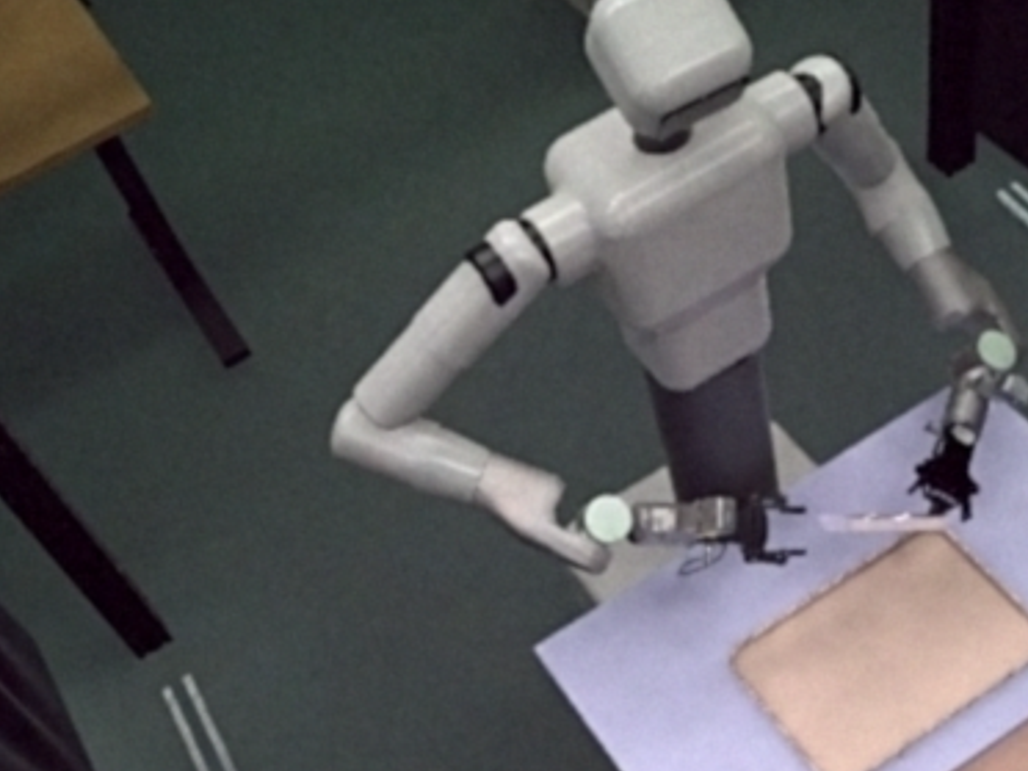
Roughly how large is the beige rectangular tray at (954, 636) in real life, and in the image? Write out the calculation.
Actual span ≈ 37.6 cm
Opposite edges: (777, 726), (995, 577)
Apparent span = √((995 − 777)² + (726 − 577)²) = 264 px
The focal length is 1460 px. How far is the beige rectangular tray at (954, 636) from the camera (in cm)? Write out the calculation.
Depth = focal length × actual span / apparent span = 1460 × 37.6 / 264 = 207.9 cm
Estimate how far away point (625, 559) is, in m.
2.604
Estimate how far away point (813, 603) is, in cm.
206.0
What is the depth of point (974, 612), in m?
2.008
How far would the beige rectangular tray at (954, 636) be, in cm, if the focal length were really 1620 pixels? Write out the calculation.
Depth = focal length × actual span / apparent span = 1620 × 37.6 / 264 = 230.7 cm
